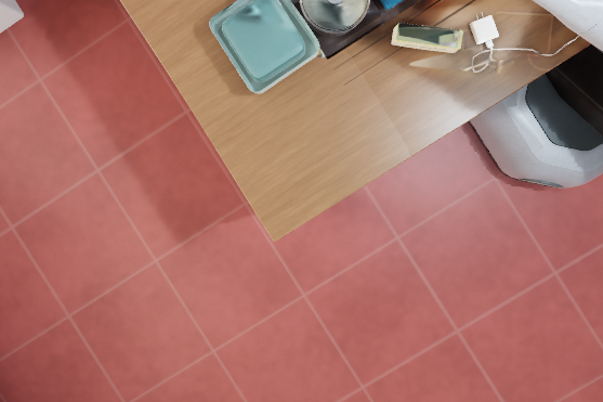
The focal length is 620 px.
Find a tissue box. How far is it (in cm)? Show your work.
Location: (443, 38)
Edge pixels: (392, 33), (462, 42)
Span in the image = sqrt((462 - 392)**2 + (42 - 33)**2) = 71 px
True span ~ 15.9 cm
Distance = focal length * true span / span in the image = 620 * 15.9 / 71 = 138.8 cm
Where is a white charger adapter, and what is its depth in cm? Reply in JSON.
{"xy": [483, 34], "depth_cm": 147.7}
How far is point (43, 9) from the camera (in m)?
2.301
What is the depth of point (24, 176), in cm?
234.0
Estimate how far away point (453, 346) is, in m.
2.247
